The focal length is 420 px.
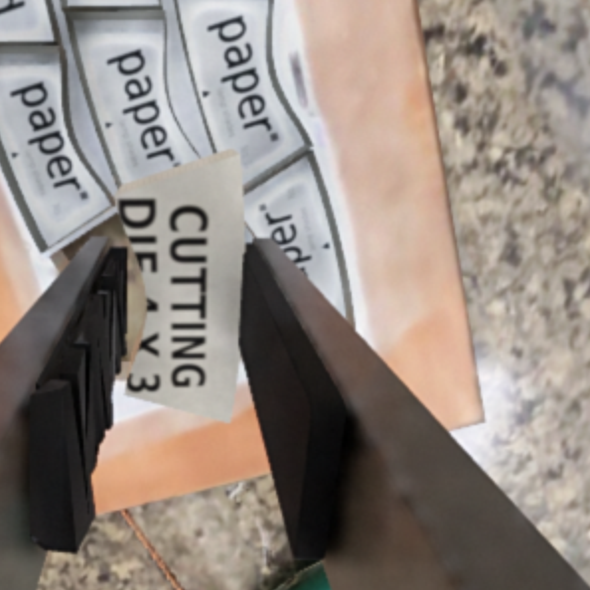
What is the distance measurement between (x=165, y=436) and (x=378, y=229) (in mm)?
94

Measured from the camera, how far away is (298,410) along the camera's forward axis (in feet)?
0.14

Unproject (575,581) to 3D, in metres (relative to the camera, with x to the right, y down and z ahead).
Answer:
(0.013, 0.014, 0.030)

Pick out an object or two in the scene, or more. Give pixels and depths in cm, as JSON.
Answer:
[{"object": "white block", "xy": [197, 249], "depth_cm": 7.2}]

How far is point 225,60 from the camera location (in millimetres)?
103

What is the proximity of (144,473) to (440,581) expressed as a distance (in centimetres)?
13.4

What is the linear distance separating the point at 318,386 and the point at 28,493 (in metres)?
0.03

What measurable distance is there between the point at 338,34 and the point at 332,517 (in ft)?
0.36

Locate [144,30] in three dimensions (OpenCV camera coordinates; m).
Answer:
(-0.040, -0.070, 0.094)

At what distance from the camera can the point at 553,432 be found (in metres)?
0.19

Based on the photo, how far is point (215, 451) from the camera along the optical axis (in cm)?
14.4

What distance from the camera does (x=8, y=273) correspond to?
0.10m

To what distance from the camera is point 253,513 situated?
0.17m

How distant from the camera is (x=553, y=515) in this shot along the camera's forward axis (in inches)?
8.05

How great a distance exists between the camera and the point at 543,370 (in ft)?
0.59
